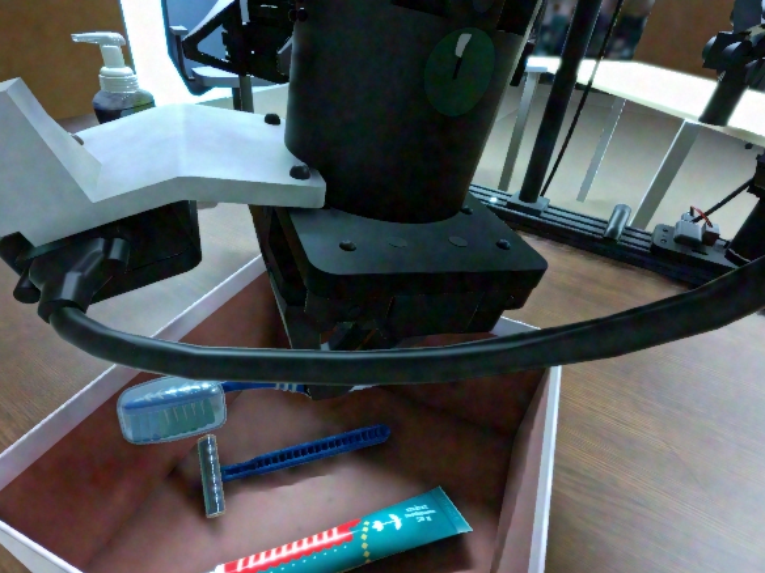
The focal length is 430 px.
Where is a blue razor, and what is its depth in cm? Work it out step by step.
Location: (376, 433)
Endpoints: (221, 475), (390, 430)
Size in the image = √((390 - 221)² + (475 - 430)²) = 175 px
True size ≈ 10.5 cm
Depth = focal length × true size / size in the image = 430 × 10.5 / 175 = 25.8 cm
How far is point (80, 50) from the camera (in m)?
0.761
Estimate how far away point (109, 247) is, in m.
0.093
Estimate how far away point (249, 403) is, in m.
0.294
